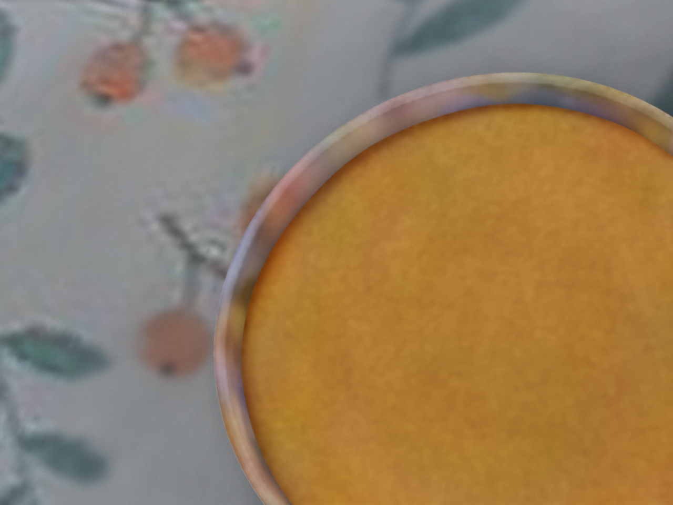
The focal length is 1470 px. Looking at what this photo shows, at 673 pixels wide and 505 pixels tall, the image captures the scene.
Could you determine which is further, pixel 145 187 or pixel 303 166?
pixel 145 187

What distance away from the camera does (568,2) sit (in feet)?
1.270

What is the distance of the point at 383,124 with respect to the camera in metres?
0.329

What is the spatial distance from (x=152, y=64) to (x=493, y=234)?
135 mm

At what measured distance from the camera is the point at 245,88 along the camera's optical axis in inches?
15.71

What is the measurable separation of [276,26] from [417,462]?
152 mm

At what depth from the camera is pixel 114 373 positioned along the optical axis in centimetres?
37.3

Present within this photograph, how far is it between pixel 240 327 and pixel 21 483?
8.5 centimetres

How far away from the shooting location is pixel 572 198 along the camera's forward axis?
1.034ft

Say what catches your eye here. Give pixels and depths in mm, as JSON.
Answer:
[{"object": "bowl", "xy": [373, 129], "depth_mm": 329}]

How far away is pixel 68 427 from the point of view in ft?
1.213

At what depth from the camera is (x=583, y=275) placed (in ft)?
1.009

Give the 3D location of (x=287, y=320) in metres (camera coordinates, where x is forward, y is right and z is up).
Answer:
(0.319, -0.011, -0.015)

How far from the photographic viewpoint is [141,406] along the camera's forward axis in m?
0.368

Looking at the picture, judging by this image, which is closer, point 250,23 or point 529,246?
point 529,246

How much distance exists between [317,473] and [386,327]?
3.4cm

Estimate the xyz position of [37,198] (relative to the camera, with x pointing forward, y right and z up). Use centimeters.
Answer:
(40.0, -8.1, 1.5)

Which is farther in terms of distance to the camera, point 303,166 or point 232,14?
point 232,14
